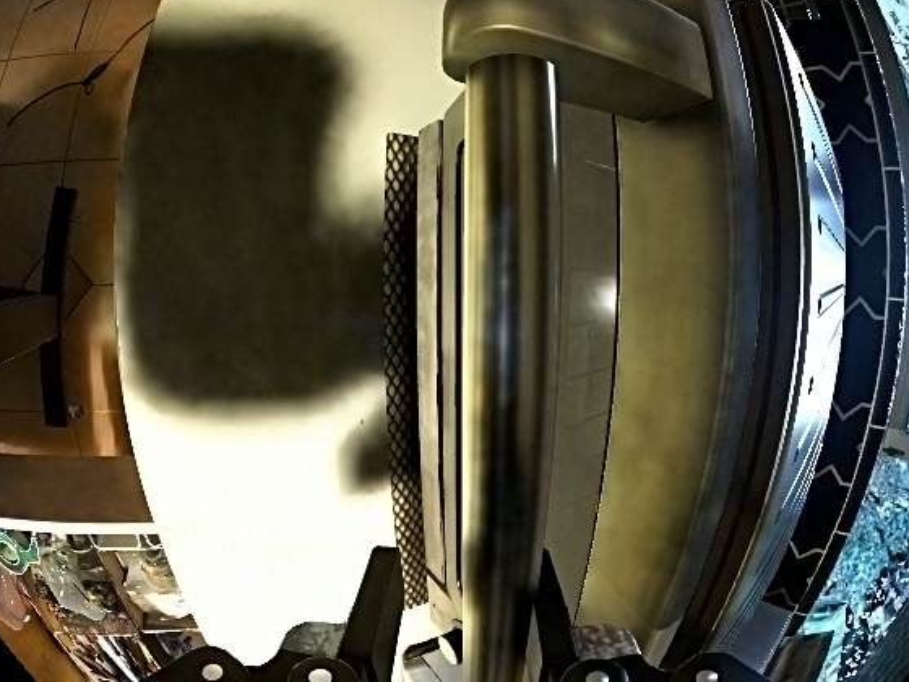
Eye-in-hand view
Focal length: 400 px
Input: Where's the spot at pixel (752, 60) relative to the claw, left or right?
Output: Right.
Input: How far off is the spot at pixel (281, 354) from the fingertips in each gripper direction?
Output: 122 mm to the left; 19 mm up; 159 mm forward.
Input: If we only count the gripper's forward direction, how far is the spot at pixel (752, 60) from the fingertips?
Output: Around 16 mm.
